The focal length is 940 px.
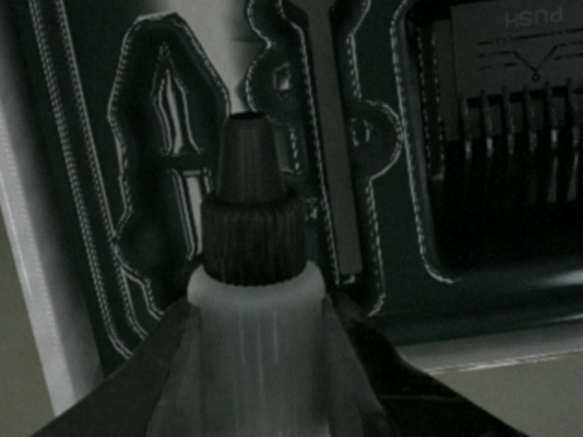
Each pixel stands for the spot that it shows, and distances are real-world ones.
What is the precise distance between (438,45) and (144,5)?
0.204ft

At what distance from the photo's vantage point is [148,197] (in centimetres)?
19.9

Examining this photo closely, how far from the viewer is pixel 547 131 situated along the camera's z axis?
0.663 ft

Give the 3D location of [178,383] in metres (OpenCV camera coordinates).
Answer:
(-0.013, 0.019, 0.106)

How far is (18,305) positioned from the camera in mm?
259

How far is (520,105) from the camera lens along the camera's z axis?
0.665 feet

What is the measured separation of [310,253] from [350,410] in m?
0.10

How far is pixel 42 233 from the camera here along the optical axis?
0.19 metres

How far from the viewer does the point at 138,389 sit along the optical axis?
102 millimetres

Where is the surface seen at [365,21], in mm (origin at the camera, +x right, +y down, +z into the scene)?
(14, -38, 182)

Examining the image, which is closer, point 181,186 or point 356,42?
point 356,42

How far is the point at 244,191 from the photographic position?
0.13 m

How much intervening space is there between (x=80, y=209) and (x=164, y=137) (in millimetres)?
24

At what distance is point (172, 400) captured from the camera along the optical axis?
3.92 inches

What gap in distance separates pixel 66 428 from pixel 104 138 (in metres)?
0.10

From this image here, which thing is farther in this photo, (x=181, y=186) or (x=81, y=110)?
(x=181, y=186)

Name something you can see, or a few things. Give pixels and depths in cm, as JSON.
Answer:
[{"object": "small white oil bottle", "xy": [277, 355], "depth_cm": 13.7}, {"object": "black comb attachment", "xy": [474, 48], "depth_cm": 19.7}]

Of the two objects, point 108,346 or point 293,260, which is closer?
point 293,260
